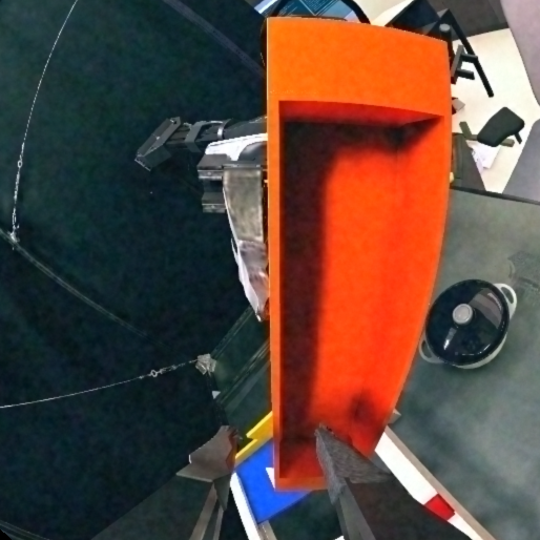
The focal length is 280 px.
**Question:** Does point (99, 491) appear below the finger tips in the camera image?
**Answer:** yes

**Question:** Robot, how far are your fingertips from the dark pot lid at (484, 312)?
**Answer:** 12.0 in

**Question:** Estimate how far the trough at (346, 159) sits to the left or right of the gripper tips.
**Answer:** right: 1.0 in

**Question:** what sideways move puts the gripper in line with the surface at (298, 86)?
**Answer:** right: 0.2 in

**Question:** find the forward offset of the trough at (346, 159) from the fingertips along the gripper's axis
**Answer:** 1.6 in

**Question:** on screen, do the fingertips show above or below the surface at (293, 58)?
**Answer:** below

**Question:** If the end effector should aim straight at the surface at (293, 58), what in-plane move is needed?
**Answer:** right: 0.1 in, up: 4.9 in

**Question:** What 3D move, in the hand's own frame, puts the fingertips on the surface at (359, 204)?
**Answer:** right: 1.2 in, up: 3.2 in, forward: 1.6 in

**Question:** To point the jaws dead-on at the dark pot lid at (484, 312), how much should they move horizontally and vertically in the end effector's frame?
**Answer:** right: 9.9 in, down: 2.5 in

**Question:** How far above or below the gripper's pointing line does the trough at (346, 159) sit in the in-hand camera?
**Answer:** up: 3.8 in

